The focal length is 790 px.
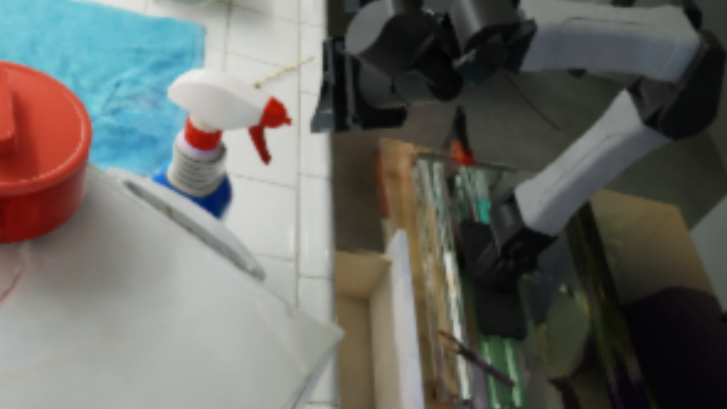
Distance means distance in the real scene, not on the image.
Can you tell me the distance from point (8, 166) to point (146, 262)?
0.112 m

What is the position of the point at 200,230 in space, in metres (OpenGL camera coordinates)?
(-0.124, -0.021, -0.606)

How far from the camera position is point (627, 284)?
1.264m

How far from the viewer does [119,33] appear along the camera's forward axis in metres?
1.018

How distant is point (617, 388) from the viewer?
108.9 cm

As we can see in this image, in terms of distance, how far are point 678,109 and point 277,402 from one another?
55.3cm

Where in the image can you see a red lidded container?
(8, 136)

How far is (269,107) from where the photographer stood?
0.618 meters

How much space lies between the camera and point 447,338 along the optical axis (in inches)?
39.86

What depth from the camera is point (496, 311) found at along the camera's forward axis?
42.01 inches

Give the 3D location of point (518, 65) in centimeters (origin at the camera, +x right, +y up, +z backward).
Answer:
(15.2, 13.5, -77.6)

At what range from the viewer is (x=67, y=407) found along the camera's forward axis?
477 millimetres

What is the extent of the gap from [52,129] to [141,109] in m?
0.412

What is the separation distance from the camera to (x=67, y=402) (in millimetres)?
479
